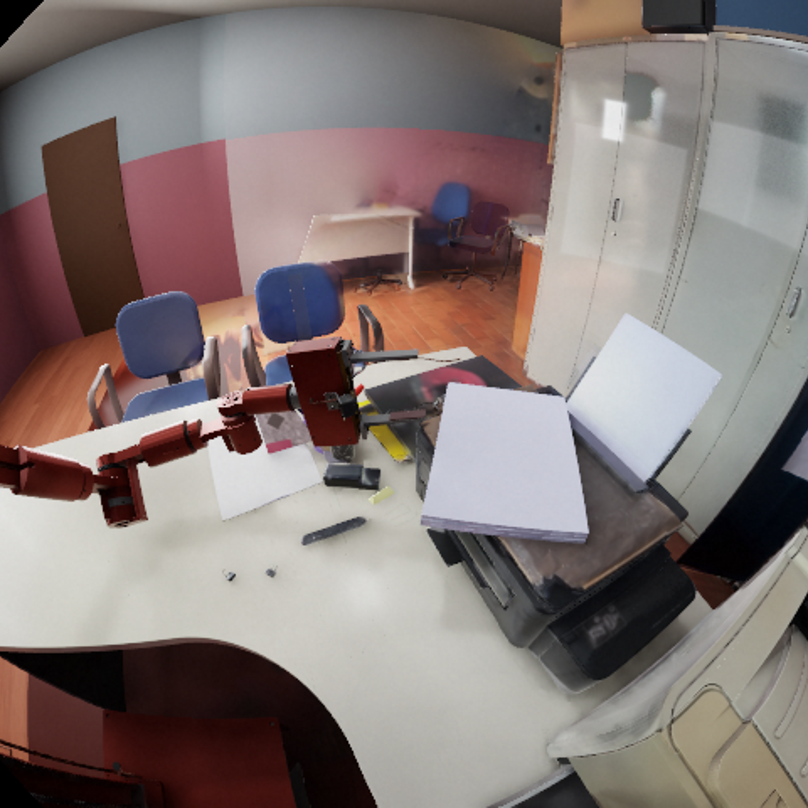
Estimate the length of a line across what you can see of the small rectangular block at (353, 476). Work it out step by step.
Real size ≈ 11.0 cm
Endpoints: (323, 473), (380, 479)
Size in pixels = √((380 - 323)² + (479 - 473)²) = 57 px
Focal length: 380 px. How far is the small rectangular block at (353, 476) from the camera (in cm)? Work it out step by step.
Distance from the camera = focal length · real size / size in pixels = 380 · 11.0 / 57 = 73.3 cm
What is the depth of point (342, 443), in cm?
58.2
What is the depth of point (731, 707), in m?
0.18
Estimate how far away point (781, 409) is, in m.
0.92
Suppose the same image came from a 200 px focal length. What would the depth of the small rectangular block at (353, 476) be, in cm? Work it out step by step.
Distance from the camera = focal length · real size / size in pixels = 200 · 11.0 / 57 = 38.6 cm
